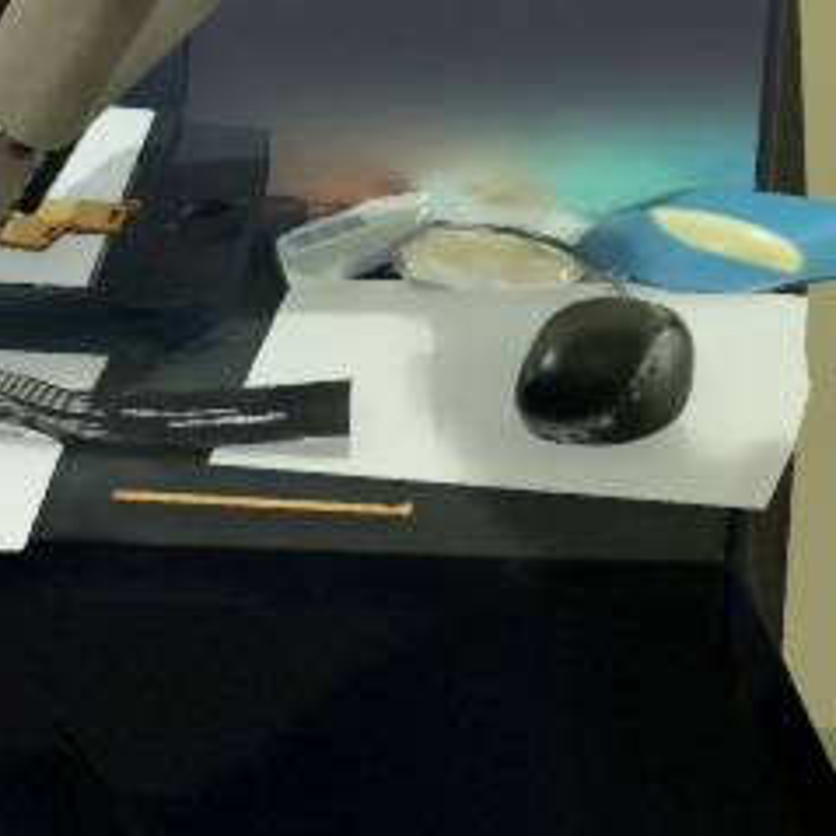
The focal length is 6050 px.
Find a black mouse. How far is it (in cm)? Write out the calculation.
Location: (645, 383)
Edges: (518, 372), (692, 372)
Size in the image = 692 - 518 = 174 px
Actual size ≈ 6.6 cm
Depth = focal length * actual size / size in the image = 6050 * 6.6 / 174 = 229.5 cm
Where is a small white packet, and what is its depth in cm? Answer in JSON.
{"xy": [334, 243], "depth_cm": 237.0}
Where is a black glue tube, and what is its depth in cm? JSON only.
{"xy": [96, 418], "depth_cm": 225.6}
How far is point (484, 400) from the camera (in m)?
2.270
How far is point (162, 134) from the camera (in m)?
2.429
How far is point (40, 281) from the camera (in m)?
2.306
